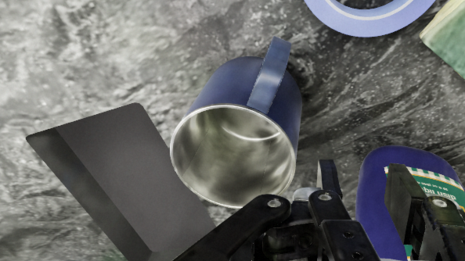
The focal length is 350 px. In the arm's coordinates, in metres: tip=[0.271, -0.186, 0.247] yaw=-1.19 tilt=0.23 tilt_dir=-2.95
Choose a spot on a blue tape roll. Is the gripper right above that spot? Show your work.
Blue tape roll: pixel (377, 16)
Spot straight below the gripper: (342, 69)
Gap right in the image ~ 0.018 m
Gap up in the image ~ 0.050 m
Image right, in the arm's axes = (cos(yaw), sin(yaw)) = (cos(-1.19), sin(-1.19)) = (0.372, -0.928)
Image up, in the arm's axes = (-sin(yaw), cos(yaw)) = (0.928, 0.372)
Move = gap right * image right + gap up * image up = 0.018 * (0.372, -0.928) + 0.050 * (0.928, 0.372) = (0.053, 0.002) m
Goal = tip + move = (0.271, -0.186) + (0.053, 0.002) = (0.324, -0.184) m
Length of the move = sqrt(0.053**2 + 0.002**2) = 0.053 m
Lined up (within 0.02 m)? 0.053 >= 0.02, so no
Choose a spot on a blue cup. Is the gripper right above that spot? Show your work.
Blue cup: pixel (238, 101)
Spot straight below the gripper: (342, 69)
Gap right in the image ~ -0.072 m
Gap up in the image ~ 0.008 m, ignoring height (the point only appears below the landing spot because of the viewpoint)
Image right, in the arm's axes = (cos(yaw), sin(yaw)) = (cos(-1.19), sin(-1.19)) = (0.372, -0.928)
Image up, in the arm's axes = (-sin(yaw), cos(yaw)) = (0.928, 0.372)
Move = gap right * image right + gap up * image up = -0.072 * (0.372, -0.928) + 0.008 * (0.928, 0.372) = (-0.019, 0.070) m
Goal = tip + move = (0.271, -0.186) + (-0.019, 0.070) = (0.252, -0.116) m
Length of the move = sqrt((-0.019)**2 + 0.070**2) = 0.073 m
Lined up (within 0.02 m)? 0.073 >= 0.02, so no
